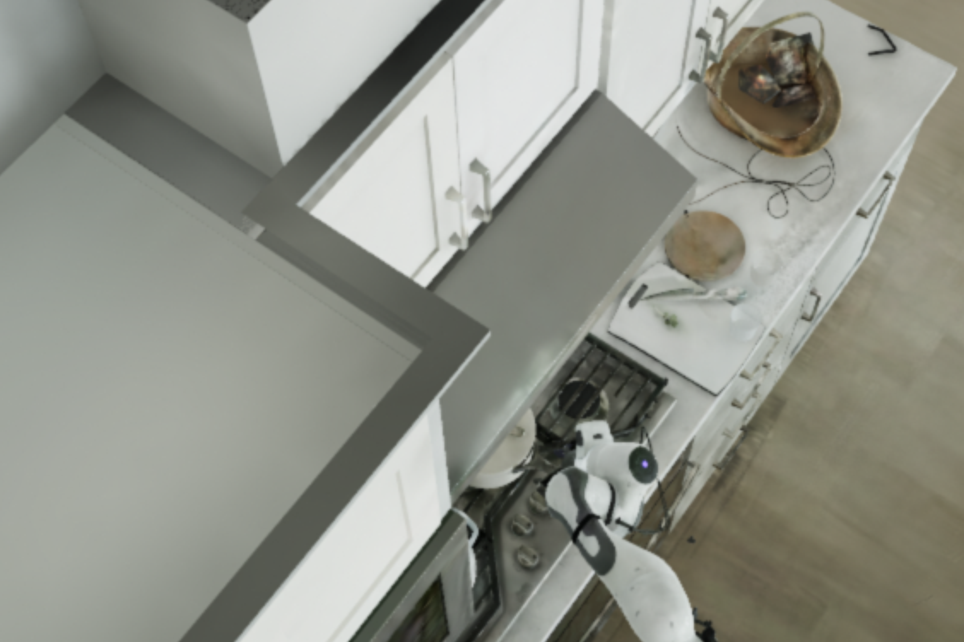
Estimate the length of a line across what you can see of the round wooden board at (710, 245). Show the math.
Physical size ≈ 18.5 cm
Edges: (664, 245), (745, 245)
Size in the image = 745 - 664 = 81 px
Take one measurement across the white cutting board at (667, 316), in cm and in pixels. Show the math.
Physical size ≈ 31.2 cm
Edges: (625, 292), (745, 363)
Size in the image = √((745 - 625)² + (363 - 292)²) = 139 px
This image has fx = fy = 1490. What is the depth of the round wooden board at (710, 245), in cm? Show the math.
Depth = focal length × physical size / size in the image = 1490 × 18.5 / 81 = 340.3 cm
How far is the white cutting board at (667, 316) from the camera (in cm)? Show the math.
Depth = focal length × physical size / size in the image = 1490 × 31.2 / 139 = 334.4 cm
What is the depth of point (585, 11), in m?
2.264
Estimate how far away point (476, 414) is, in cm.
232.6
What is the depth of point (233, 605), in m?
1.512
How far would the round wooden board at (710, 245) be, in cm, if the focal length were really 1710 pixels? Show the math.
Depth = focal length × physical size / size in the image = 1710 × 18.5 / 81 = 390.6 cm
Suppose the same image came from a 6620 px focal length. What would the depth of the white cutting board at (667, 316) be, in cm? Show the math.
Depth = focal length × physical size / size in the image = 6620 × 31.2 / 139 = 1485.9 cm
